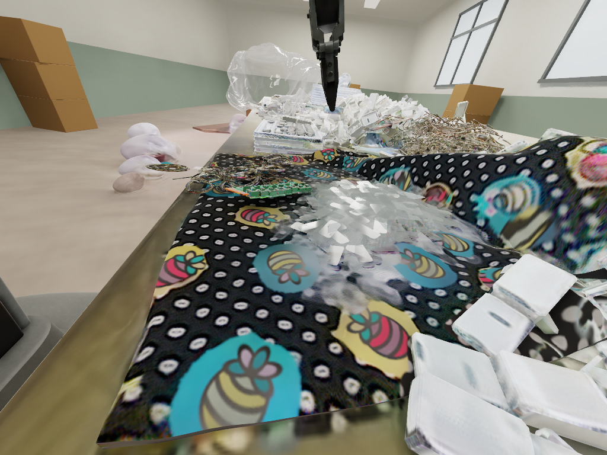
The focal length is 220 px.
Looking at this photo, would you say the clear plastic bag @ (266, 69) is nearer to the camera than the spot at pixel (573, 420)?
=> No
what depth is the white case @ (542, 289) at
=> 90 mm
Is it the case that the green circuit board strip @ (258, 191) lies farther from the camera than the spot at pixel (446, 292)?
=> Yes
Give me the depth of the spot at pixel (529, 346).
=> 86 mm
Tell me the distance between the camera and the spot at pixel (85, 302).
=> 574 mm
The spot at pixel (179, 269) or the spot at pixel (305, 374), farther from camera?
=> The spot at pixel (179, 269)
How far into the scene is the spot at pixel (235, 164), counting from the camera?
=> 233 mm
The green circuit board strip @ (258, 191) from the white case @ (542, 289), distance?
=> 150 mm
